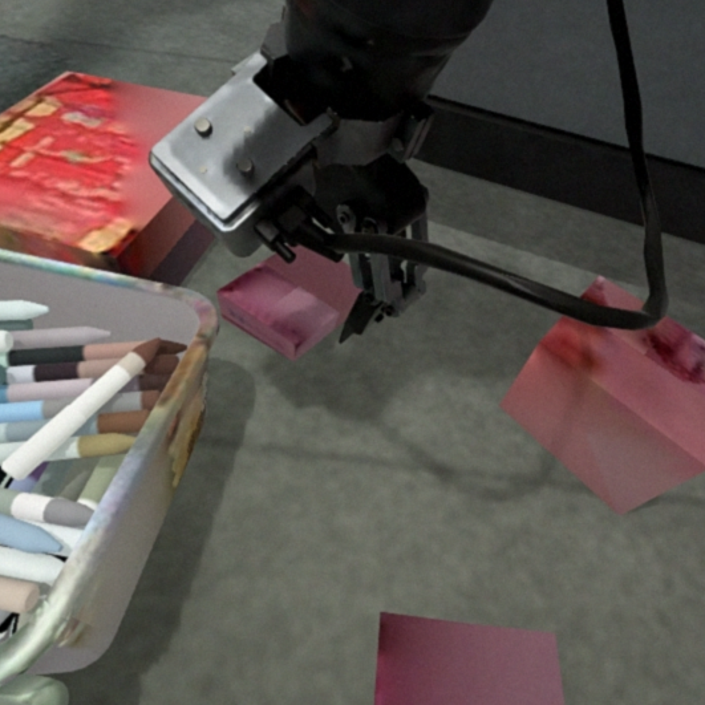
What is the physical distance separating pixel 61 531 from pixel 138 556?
0.043 metres

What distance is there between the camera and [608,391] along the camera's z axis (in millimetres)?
242

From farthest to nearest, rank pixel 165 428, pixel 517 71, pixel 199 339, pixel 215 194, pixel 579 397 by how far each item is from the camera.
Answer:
pixel 517 71 > pixel 579 397 > pixel 199 339 > pixel 165 428 > pixel 215 194

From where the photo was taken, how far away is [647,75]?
0.286m

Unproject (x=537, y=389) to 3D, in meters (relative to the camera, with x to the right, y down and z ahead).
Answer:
(0.104, 0.021, 0.278)

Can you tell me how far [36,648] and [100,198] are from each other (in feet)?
0.854

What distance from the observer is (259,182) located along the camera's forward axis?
0.168 m

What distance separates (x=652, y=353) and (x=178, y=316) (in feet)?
0.805

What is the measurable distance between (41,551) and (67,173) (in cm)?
25.3

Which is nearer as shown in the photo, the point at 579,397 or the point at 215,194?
the point at 215,194

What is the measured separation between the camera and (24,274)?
0.855 ft

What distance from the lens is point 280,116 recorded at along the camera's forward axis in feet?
0.565

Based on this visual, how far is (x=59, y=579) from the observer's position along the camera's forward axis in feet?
0.494

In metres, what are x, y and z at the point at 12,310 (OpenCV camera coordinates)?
(-0.162, -0.020, 0.247)

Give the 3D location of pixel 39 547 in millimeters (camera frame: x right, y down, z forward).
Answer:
(-109, 68, 177)

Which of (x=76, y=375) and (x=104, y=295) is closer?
(x=76, y=375)

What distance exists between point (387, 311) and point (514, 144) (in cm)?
17.9

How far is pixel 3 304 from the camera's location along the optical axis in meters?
0.247

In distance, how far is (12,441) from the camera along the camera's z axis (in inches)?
8.53

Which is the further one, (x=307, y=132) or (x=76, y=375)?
(x=76, y=375)

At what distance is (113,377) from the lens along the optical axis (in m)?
0.223

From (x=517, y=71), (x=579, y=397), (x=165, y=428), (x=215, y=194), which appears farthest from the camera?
(x=517, y=71)

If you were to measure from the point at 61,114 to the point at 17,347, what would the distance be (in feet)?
0.728
